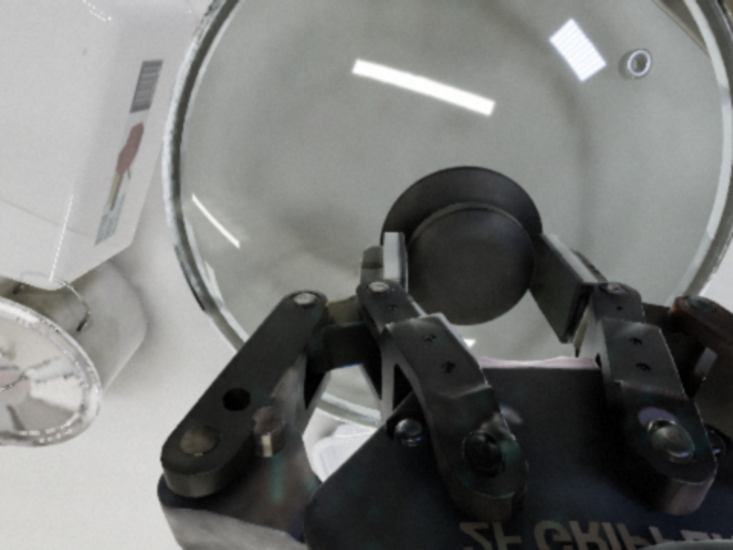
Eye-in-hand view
1. Where along the depth axis is the point at (498, 181), counting from the camera?
From where the picture was taken, the point at (498, 181) is about 6.4 inches away.
2. Which has the larger depth value, the point at (718, 329) or the point at (469, 527)?
Comparing the point at (718, 329) with the point at (469, 527), the object at greater depth is the point at (718, 329).
3. Estimate how far from the lens the point at (216, 546) is.
From the viewpoint of this photo, the point at (216, 546) is 3.1 inches away.
4. distance from camera to the point at (396, 286)?
The distance from the camera to the point at (396, 286) is 4.8 inches.
5. Depth reading at the point at (556, 320)?
The estimated depth of the point at (556, 320) from the camera is 5.5 inches.
